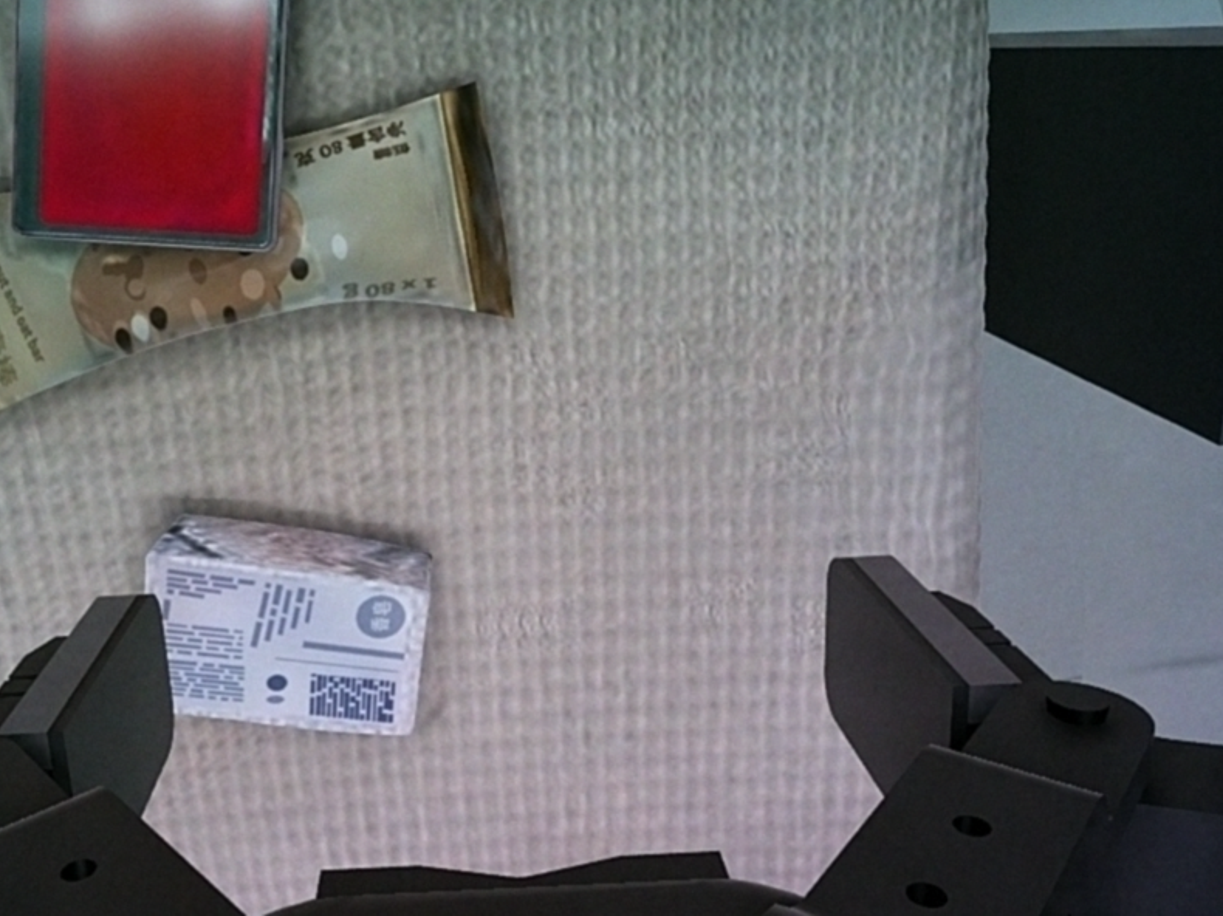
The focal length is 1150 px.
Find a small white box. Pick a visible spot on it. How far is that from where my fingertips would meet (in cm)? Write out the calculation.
Where the fingertips would meet: pixel (493, 624), depth ≈ 15.5 cm
Small white box: pixel (209, 579), depth ≈ 38.6 cm
Forward = object depth - fingertip depth = 38.6 - 15.5 = 23.1 cm
Right of the fingertips ≈ -8.6 cm
Down from the fingertips ≈ 2.6 cm
Distance = √(forward² + right² + down²) = √(23.1² + (-8.6)² + 2.6²) = 24.8 cm
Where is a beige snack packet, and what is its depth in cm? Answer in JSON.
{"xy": [363, 203], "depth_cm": 35.4}
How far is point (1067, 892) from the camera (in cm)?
7.6
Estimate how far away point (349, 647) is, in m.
0.396
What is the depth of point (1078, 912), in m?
0.080
